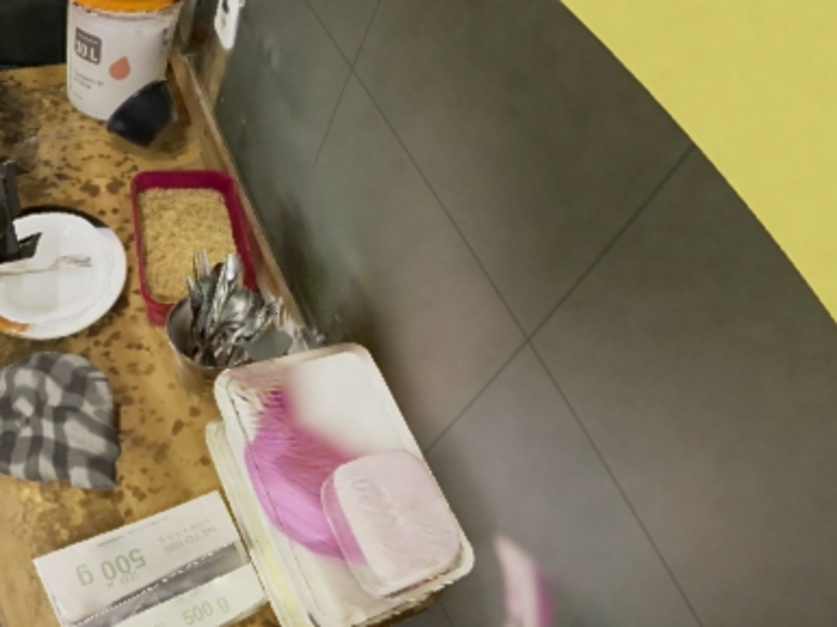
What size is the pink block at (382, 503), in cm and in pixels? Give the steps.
Actual span ≈ 14.5 cm
Opposite edges: (359, 457), (421, 581)
Span in the image = √((421 - 359)² + (581 - 457)²) = 139 px
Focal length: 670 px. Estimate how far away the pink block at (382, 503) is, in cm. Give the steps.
Depth = focal length · actual span / span in the image = 670 · 14.5 / 139 = 69.9 cm
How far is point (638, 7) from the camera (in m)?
0.464
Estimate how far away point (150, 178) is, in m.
1.066
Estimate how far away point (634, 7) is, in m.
0.467
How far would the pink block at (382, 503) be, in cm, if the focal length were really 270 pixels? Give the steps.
Depth = focal length · actual span / span in the image = 270 · 14.5 / 139 = 28.2 cm
